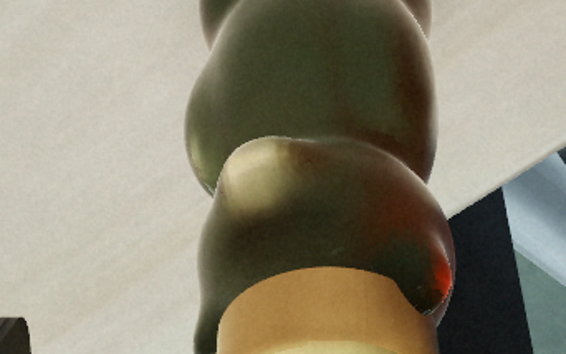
(1) How far does pixel (215, 174) lie from the point of view of this shot (millimetres)? Format: JSON
Solution: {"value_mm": 226}
(2) nearer the camera? pixel (528, 209) or the honey bottle located at (270, 111)
Format: JSON
Solution: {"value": "honey bottle located at (270, 111)"}
(3) Compute the depth of pixel (389, 328) in camera coordinates. Give it in millimetres. Format: JSON
Solution: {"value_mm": 176}
(4) does pixel (22, 288) sit closer to the lens than pixel (427, 351) does
Format: JSON
Solution: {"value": false}
(5) need distance pixel (215, 174) to the honey bottle located at (270, 111)
Give it in millimetres. Format: JSON
Solution: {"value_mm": 21}
(6) How far off is pixel (346, 91) from whoever took this picture (millimetres)? Format: JSON
Solution: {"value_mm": 213}
(7) Pixel (302, 110) — depth (millimetres)? Format: JSON
Solution: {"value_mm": 212}
